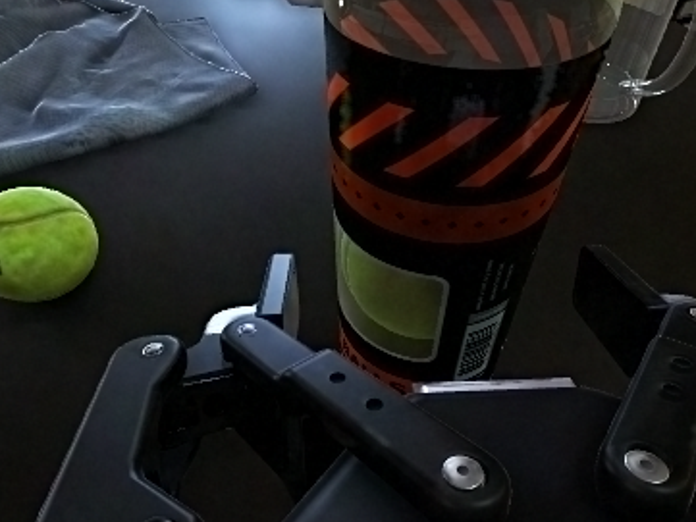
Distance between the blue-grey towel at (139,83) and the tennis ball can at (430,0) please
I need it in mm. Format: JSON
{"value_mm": 440}

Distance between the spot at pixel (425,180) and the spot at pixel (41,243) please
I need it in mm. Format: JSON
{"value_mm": 236}

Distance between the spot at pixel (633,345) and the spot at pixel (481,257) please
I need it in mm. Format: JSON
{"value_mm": 45}

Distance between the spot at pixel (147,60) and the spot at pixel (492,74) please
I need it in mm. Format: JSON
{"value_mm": 476}

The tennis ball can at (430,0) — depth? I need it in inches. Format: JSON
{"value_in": 3.9}

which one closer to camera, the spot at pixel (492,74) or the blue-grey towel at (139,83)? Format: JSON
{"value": "spot at pixel (492,74)"}

